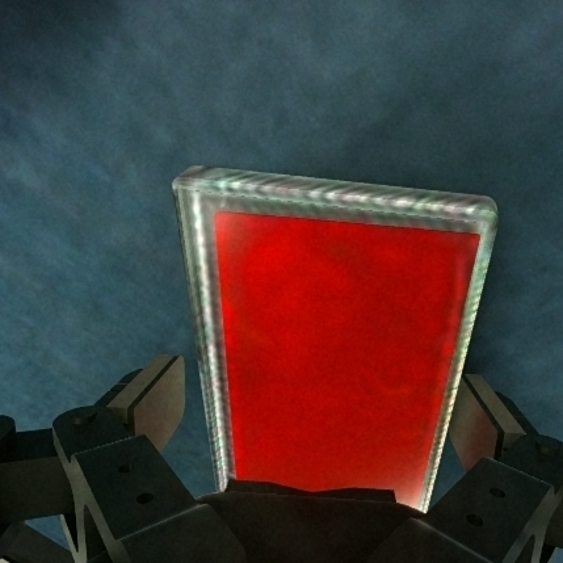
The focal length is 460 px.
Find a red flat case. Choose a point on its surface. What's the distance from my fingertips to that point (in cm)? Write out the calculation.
Where the fingertips would meet: at (318, 384), depth ≈ 15.1 cm
Red flat case: at (332, 340), depth ≈ 13.4 cm
Ahead = object depth - fingertip depth = 13.4 - 15.1 = -1.7 cm
Right of the fingertips ≈ 0.4 cm
Down from the fingertips ≈ -1.6 cm
Total distance = √(ahead² + right² + down²) = √((-1.7)² + 0.4² + (-1.6)²) = 2.4 cm
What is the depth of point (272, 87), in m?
0.115
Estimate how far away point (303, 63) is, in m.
0.111
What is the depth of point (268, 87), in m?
0.115
